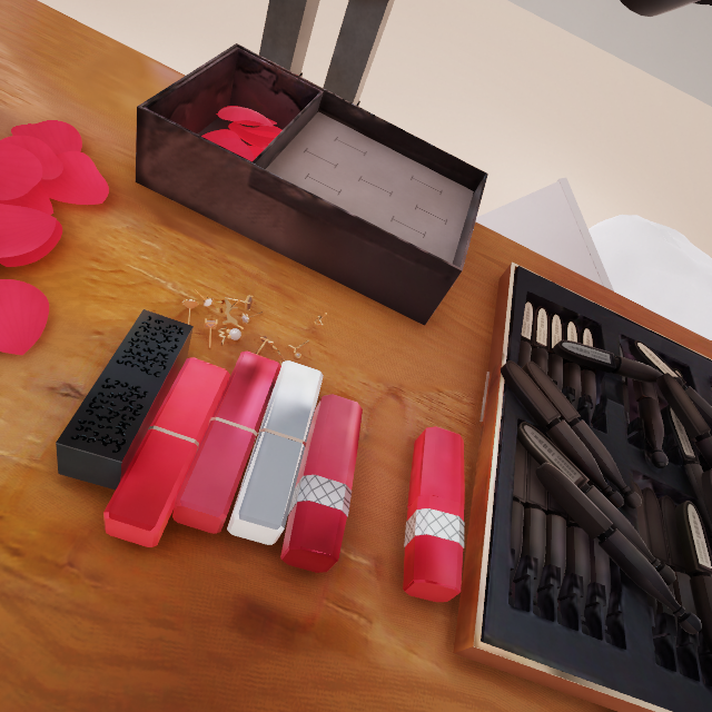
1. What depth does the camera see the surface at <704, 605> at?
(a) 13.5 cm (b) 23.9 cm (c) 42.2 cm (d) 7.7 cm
b
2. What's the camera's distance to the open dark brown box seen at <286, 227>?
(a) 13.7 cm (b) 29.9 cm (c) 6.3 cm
b
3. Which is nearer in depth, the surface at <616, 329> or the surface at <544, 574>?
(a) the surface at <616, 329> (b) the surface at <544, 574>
b
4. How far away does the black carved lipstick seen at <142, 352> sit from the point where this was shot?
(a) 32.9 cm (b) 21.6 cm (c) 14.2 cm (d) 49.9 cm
b
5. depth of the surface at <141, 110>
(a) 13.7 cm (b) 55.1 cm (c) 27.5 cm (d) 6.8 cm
c
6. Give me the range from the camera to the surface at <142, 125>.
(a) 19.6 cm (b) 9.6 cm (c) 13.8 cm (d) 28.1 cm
d
